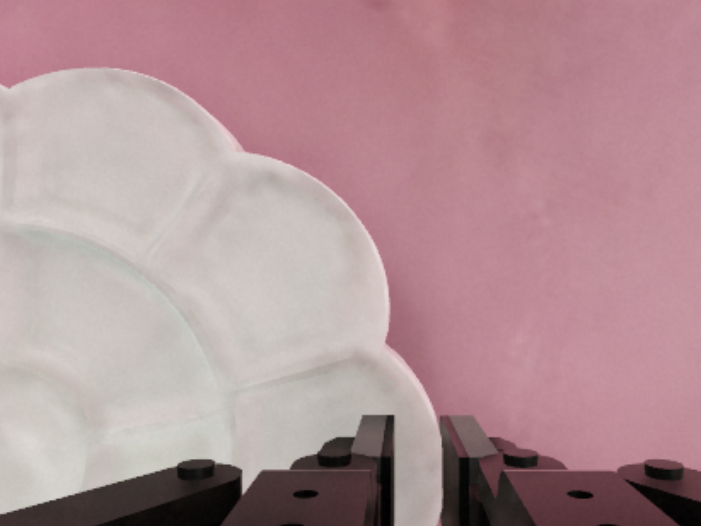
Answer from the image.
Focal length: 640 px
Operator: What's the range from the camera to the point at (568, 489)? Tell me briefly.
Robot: Close to 2.4 inches.
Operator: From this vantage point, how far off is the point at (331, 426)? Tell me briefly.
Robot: Looks like 5.4 inches.
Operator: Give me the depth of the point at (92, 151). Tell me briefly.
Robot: I'd say 5.7 inches.
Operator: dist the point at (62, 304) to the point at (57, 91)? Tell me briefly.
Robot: approx 1.8 inches
